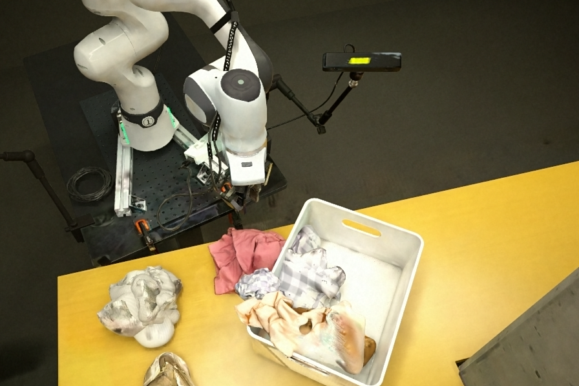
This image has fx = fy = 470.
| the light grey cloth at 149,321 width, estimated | 189 millimeters |
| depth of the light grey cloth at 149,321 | 1079 millimeters |
